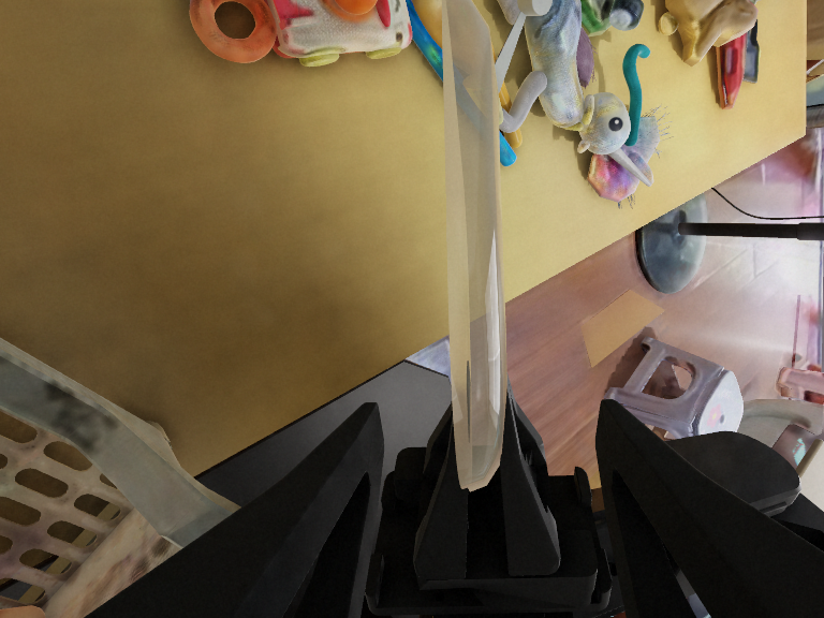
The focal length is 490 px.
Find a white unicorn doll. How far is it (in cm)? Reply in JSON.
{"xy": [569, 63], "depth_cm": 40.5}
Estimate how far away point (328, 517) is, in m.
0.077
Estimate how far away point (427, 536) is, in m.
0.184
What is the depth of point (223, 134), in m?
0.290
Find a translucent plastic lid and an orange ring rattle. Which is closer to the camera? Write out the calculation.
Translucent plastic lid: at (475, 317), depth ≈ 10.7 cm
Orange ring rattle: at (259, 44), depth ≈ 27.0 cm
Comparison: 10.7 < 27.0
Closer to the camera: translucent plastic lid
